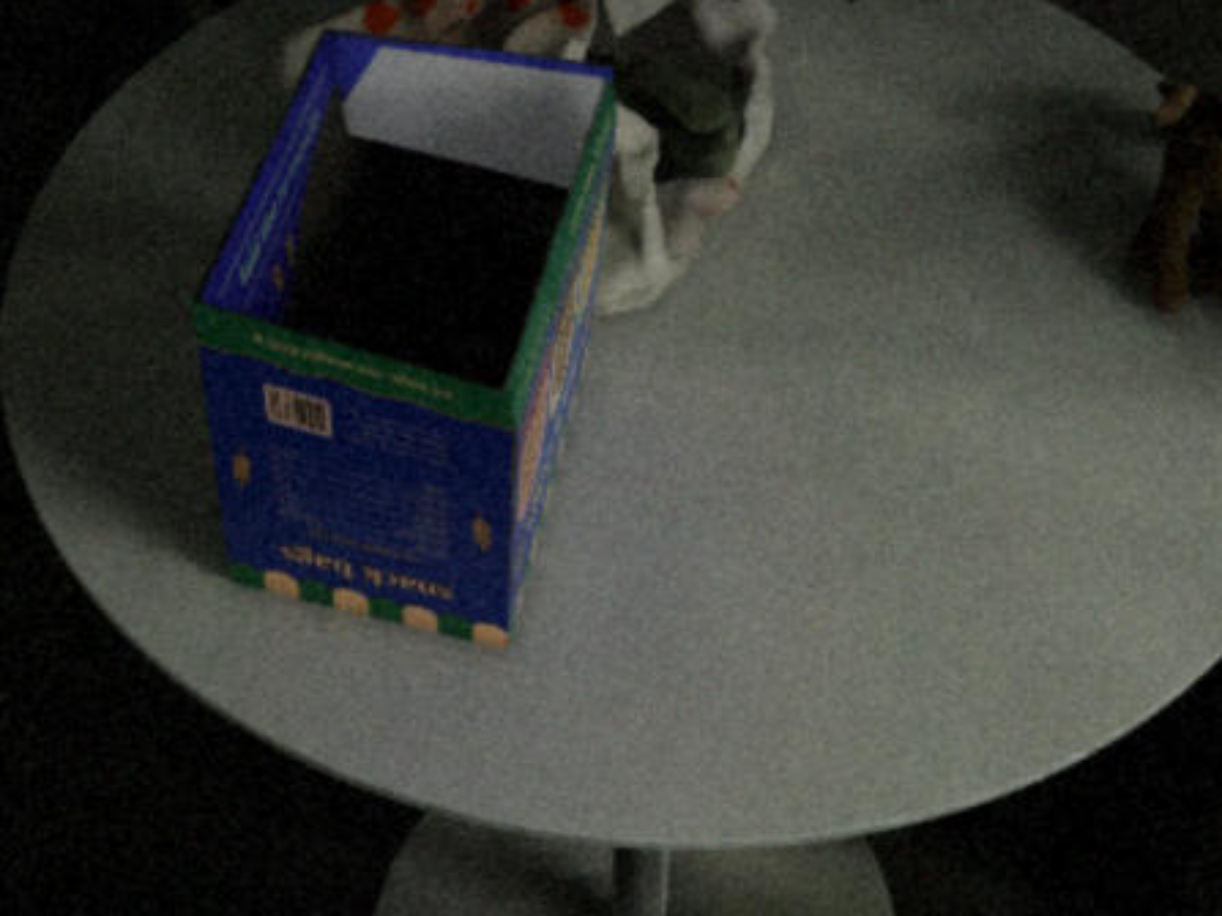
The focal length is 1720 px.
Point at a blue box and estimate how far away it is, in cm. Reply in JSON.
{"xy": [430, 321], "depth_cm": 113.9}
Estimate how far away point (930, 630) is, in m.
1.019
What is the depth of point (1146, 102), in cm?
138.3
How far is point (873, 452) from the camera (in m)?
1.106
